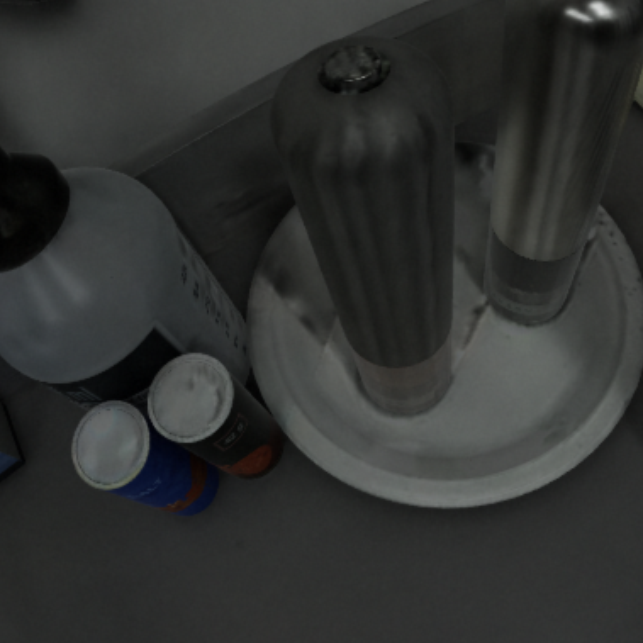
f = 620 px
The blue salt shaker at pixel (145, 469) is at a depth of 25.5 cm.
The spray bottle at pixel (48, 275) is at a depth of 22.1 cm.
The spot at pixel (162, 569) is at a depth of 32.2 cm.
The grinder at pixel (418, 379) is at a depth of 28.4 cm.
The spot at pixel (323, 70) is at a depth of 14.9 cm.
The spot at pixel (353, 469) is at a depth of 30.7 cm.
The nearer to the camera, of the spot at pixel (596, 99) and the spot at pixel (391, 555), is the spot at pixel (596, 99).
